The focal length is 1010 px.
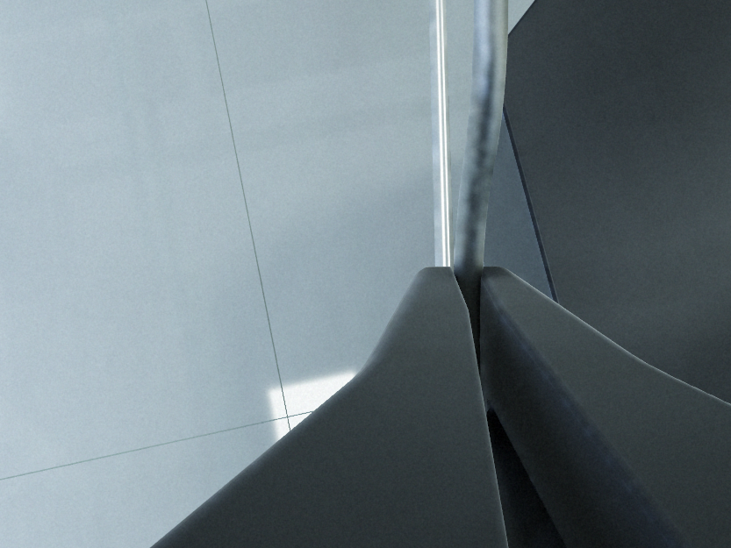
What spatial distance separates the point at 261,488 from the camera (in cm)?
4.7

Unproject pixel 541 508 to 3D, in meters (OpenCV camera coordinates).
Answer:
(0.015, 0.020, 0.087)

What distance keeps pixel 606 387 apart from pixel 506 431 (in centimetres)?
1.9

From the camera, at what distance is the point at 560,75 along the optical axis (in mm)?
720

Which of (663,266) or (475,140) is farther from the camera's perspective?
(663,266)

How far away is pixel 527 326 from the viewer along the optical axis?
0.075 m

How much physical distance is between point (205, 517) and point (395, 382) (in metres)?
0.021

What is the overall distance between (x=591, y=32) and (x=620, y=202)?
13.9cm

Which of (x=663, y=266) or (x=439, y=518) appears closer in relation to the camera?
(x=439, y=518)

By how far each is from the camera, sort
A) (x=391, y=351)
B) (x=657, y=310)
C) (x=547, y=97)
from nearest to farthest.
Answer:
(x=391, y=351) → (x=657, y=310) → (x=547, y=97)

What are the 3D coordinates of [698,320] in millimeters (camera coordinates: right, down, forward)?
(214, 30, 647)

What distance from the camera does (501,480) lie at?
0.292 ft

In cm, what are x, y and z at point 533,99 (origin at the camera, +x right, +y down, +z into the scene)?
(11.8, -12.3, 71.3)

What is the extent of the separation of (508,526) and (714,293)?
1.992 ft

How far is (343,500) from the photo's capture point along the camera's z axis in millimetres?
46

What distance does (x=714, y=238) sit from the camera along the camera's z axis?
26.36 inches

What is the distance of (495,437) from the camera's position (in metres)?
0.091

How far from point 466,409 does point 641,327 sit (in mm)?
613

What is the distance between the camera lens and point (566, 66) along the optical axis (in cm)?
72.3

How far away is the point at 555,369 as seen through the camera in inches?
2.56

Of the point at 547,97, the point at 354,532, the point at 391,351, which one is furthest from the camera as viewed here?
the point at 547,97

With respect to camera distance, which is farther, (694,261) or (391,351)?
(694,261)

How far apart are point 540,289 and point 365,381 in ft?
2.093
